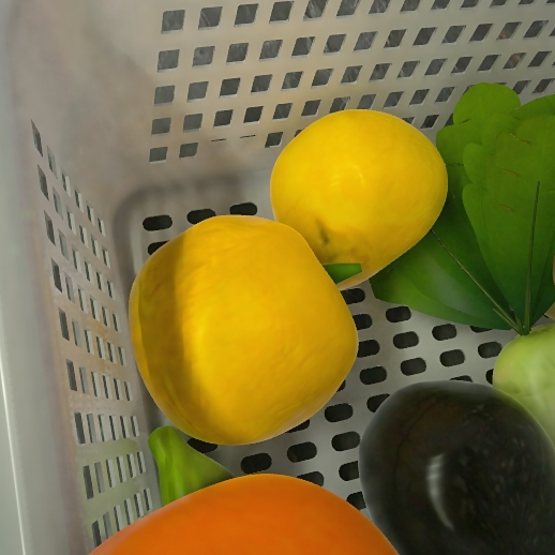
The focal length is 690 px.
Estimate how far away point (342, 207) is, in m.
0.205
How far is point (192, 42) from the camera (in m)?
0.191
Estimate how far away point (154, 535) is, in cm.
8.6
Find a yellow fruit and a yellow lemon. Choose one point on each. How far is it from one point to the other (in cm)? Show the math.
Yellow fruit: pixel (267, 317), depth ≈ 17.3 cm
Yellow lemon: pixel (353, 167), depth ≈ 20.3 cm
Difference across the image ≈ 4.9 cm
Depth difference = 20.3 - 17.3 = 3.0 cm
Total distance = sqrt(difference across the image^2 + depth difference^2) = sqrt(4.9^2 + 3.0^2) = 5.7 cm
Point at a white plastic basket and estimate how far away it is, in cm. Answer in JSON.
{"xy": [55, 55], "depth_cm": 16.6}
